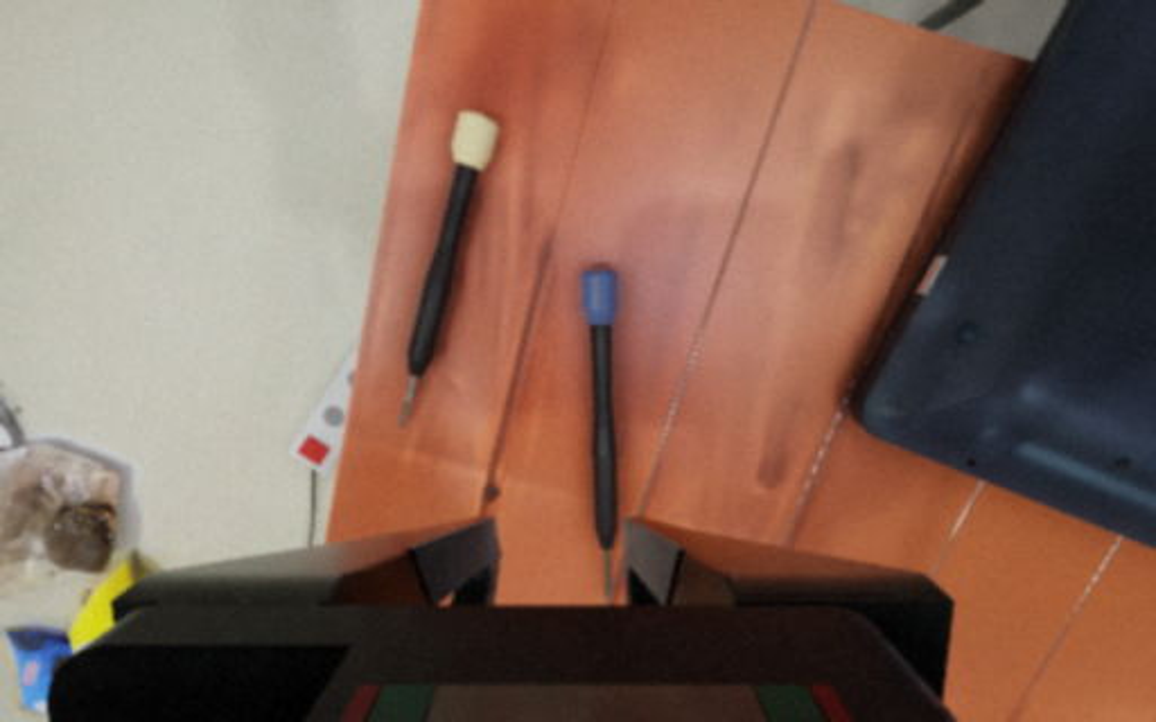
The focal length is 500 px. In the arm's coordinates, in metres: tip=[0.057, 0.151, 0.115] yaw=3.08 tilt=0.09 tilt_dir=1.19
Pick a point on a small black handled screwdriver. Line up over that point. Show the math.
Small black handled screwdriver: pixel (601, 319)
Going straight down, the gripper lands at: (571, 440)
Offset right in the image ≈ 0.010 m
Offset up in the image ≈ 0.048 m
Image right, in the arm's axes = (cos(yaw), sin(yaw)) = (cos(3.08), sin(3.08)) = (-0.998, 0.062)
Image up, in the arm's axes = (-sin(yaw), cos(yaw)) = (-0.062, -0.998)
Move = offset right * image right + offset up * image up = 0.010 * (-0.998, 0.062) + 0.048 * (-0.062, -0.998) = (-0.013, -0.047) m
New position = tip + move = (0.057, 0.151) + (-0.013, -0.047) = (0.044, 0.104) m
Length of the move = sqrt((-0.013)^2 + (-0.047)^2) = 0.049 m
Lined up before moving (within 0.02 m)? 0.049 >= 0.02, so no
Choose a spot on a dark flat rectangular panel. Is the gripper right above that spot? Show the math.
Dark flat rectangular panel: pixel (985, 165)
Going straight down, the gripper lands at: (571, 440)
Offset right in the image ≈ 0.129 m
Offset up in the image ≈ 0.096 m
Image right, in the arm's axes = (cos(yaw), sin(yaw)) = (cos(3.08), sin(3.08)) = (-0.998, 0.062)
Image up, in the arm's axes = (-sin(yaw), cos(yaw)) = (-0.062, -0.998)
Move = offset right * image right + offset up * image up = 0.129 * (-0.998, 0.062) + 0.096 * (-0.062, -0.998) = (-0.135, -0.088) m
New position = tip + move = (0.057, 0.151) + (-0.135, -0.088) = (-0.078, 0.063) m
Length of the move = sqrt((-0.135)^2 + (-0.088)^2) = 0.161 m
Lined up (within 0.02 m)? 0.161 >= 0.02, so no
